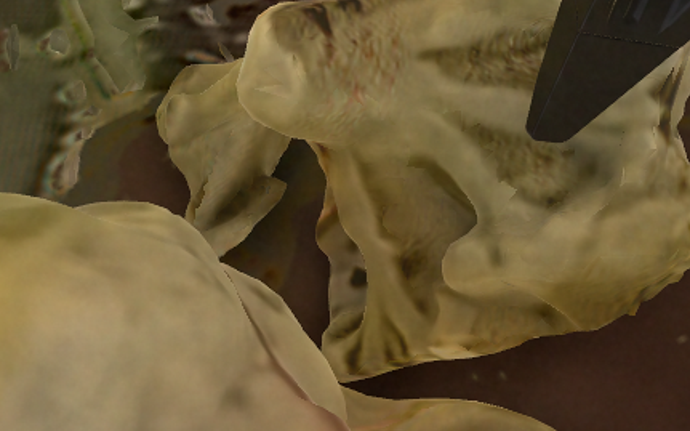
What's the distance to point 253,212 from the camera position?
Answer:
approximately 37.2 cm
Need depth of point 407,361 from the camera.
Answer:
approximately 34.0 cm
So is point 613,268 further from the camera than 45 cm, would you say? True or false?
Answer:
false
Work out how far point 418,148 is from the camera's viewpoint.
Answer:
approximately 32.1 cm
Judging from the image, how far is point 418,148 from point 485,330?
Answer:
approximately 5.8 cm
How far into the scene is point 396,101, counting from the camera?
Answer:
approximately 31.5 cm
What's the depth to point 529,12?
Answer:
approximately 31.8 cm
